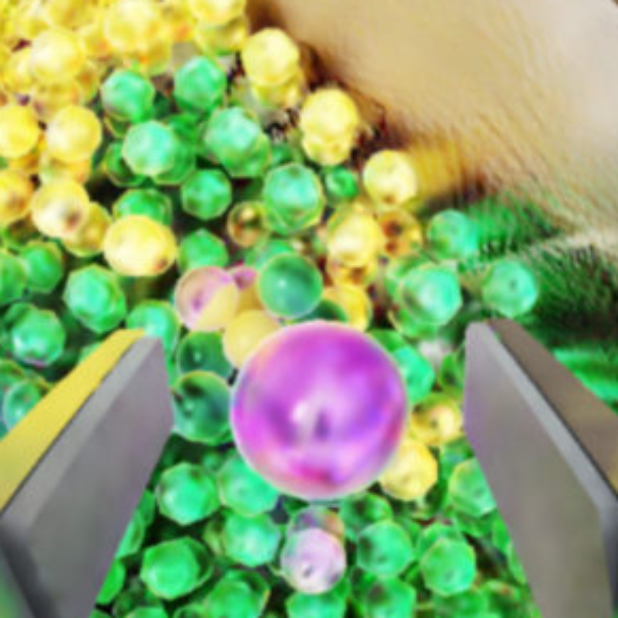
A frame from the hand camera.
Prompt: Camera-wise, the spot at pixel (x=149, y=9) or the purple bead at (x=304, y=434), which is closer? Return JSON.
Response: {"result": "purple bead at (x=304, y=434)"}

Prompt: For the spot at pixel (x=459, y=7) and the spot at pixel (x=54, y=92), whose distance to the camera is larger? Return JSON.
Response: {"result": "spot at pixel (x=54, y=92)"}

Prompt: I want to know how far the spot at pixel (x=512, y=185) is from the camera. Measure in millimetres. Return JSON.
Response: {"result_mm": 106}

Prompt: Does the camera see the spot at pixel (x=313, y=481) at a greater distance than the spot at pixel (x=398, y=32)? Return JSON.
Response: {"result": false}

Prompt: depth of the spot at pixel (x=249, y=438)
Measure in millimetres. Return JSON.
Response: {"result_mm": 81}

